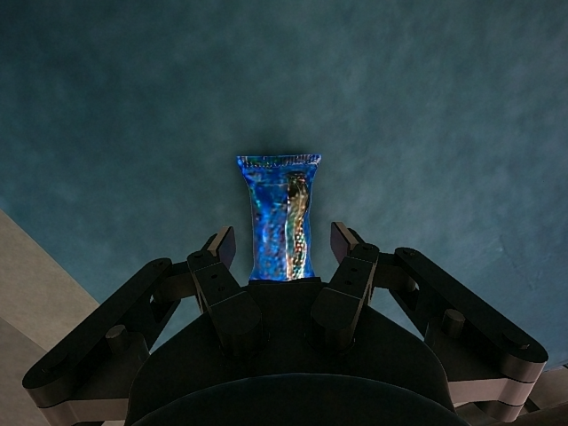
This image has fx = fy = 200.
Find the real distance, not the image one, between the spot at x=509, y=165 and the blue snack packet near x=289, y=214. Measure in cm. Looks like 20.1 cm.
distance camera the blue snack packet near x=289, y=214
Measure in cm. Its depth is about 15.1 cm.
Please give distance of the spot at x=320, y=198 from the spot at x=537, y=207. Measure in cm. About 20.6 cm apart.
